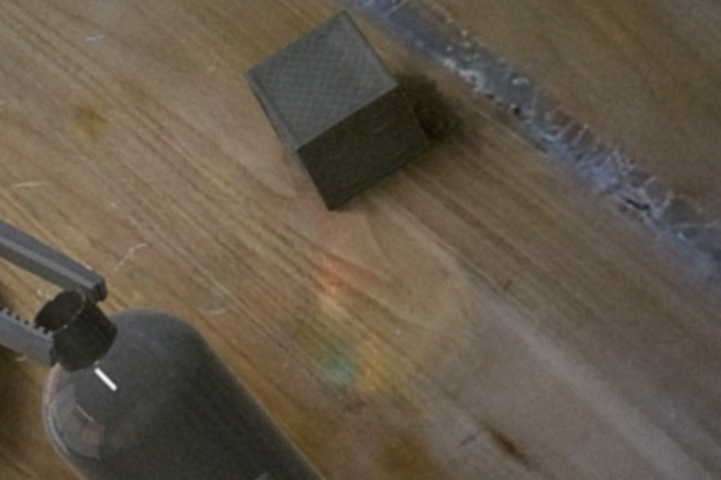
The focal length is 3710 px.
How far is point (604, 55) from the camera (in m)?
1.689
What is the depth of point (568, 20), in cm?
170.6
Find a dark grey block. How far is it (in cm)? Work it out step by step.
Position in the image: (338, 97)
Edges: (293, 40), (382, 179)
Span in pixels = sqrt((382 - 293)**2 + (179 - 40)**2) = 165 px
Actual span ~ 7.5 cm
Distance from the camera = focal length * actual span / span in pixels = 3710 * 7.5 / 165 = 168.6 cm
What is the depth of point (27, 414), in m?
1.700
